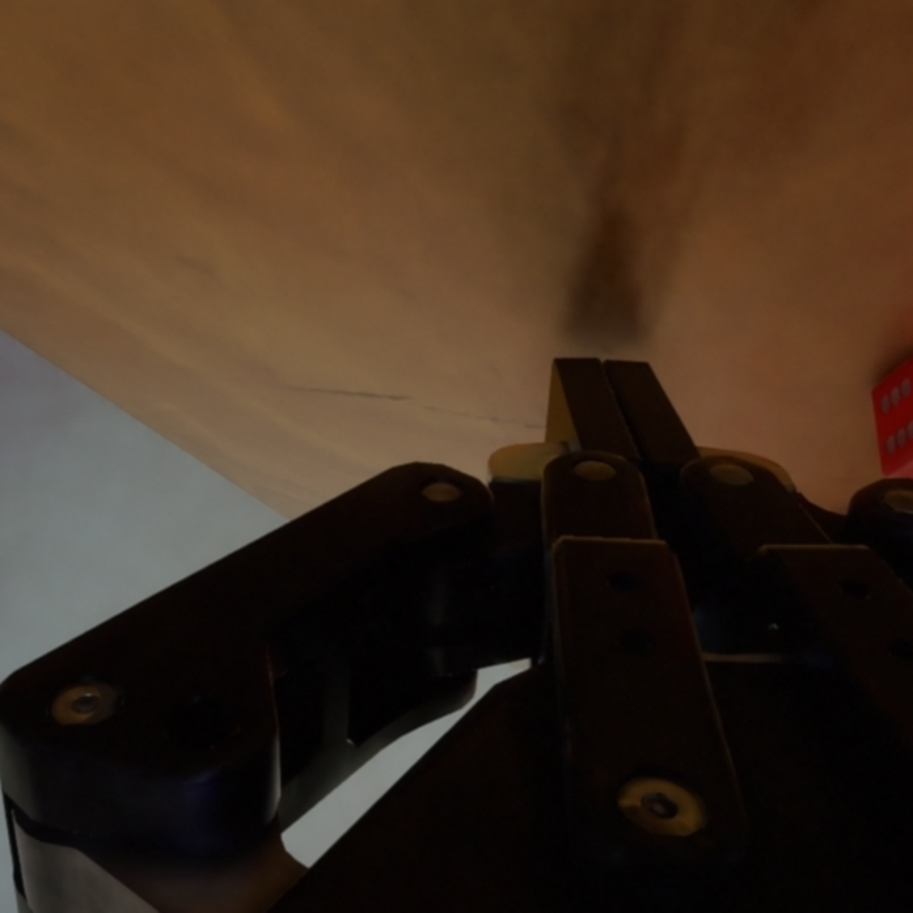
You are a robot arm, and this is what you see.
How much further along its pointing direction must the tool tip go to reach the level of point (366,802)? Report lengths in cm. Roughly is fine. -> About 27 centimetres.
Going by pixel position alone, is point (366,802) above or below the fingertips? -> Below.
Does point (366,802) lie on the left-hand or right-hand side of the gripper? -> Left.
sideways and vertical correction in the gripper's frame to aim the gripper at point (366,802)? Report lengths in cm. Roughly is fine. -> Left 5 centimetres, down 34 centimetres.
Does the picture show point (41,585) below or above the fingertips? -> Below.
